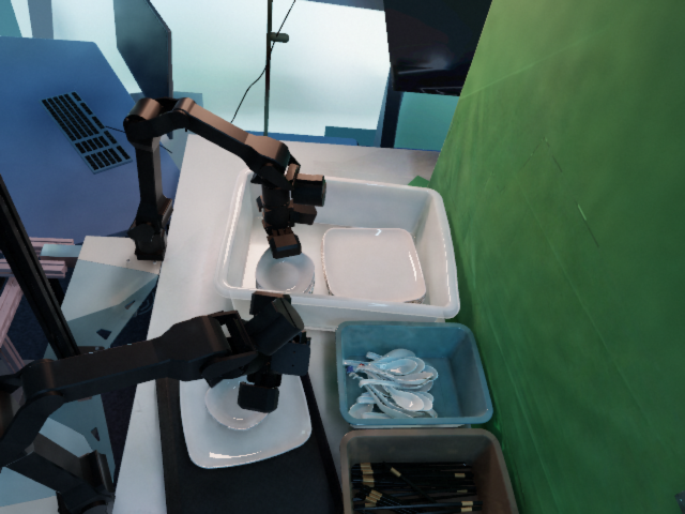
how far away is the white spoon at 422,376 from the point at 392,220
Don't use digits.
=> Forty-seven centimetres.
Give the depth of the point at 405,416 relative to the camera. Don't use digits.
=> One hundred three centimetres.
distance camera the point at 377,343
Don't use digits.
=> One hundred fourteen centimetres.
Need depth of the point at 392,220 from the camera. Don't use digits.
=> One hundred forty centimetres.
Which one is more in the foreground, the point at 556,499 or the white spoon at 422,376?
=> The point at 556,499.
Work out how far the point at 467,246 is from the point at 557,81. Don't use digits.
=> Forty-five centimetres.
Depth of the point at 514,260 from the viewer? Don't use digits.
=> Ninety-nine centimetres.
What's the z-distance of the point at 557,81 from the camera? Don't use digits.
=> Eighty-six centimetres.
